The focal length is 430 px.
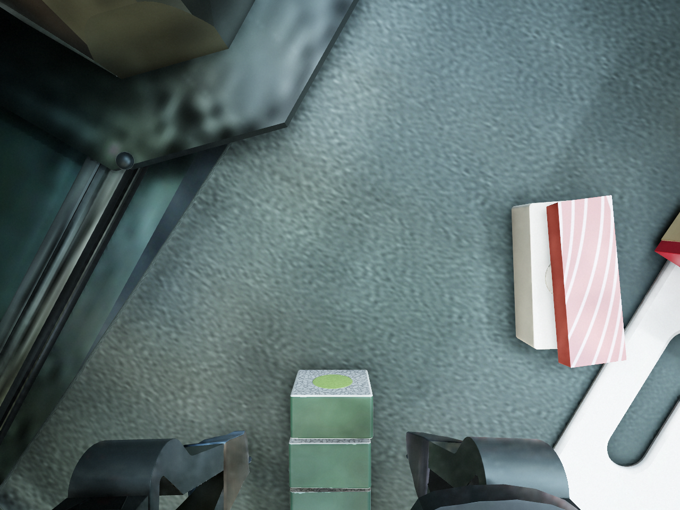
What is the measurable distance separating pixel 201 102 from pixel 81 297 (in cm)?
12.2

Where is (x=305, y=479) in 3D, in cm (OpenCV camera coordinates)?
(-1.6, 10.2, 19.5)

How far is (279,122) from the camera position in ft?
0.657

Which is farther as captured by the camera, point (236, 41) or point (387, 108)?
point (387, 108)

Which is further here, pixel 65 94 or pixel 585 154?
pixel 585 154

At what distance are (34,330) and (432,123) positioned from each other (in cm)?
22.4

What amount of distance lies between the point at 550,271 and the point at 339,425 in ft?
0.395

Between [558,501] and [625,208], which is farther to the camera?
[625,208]

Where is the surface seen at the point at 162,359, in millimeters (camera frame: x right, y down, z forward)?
(-94, 56, 230)

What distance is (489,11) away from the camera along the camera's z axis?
0.220 metres

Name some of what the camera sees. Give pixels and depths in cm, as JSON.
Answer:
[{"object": "white sushi rice block", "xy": [526, 219], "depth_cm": 20.6}, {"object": "toy salmon slice", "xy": [583, 275], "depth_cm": 19.1}]

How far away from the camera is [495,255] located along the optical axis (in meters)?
0.225

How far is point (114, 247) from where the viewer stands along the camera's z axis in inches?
9.00

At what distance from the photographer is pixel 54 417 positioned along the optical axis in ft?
0.762

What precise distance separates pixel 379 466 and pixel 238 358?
0.095 metres

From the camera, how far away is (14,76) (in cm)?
20.2

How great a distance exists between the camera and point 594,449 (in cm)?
22.4

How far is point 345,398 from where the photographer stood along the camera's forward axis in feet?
0.633
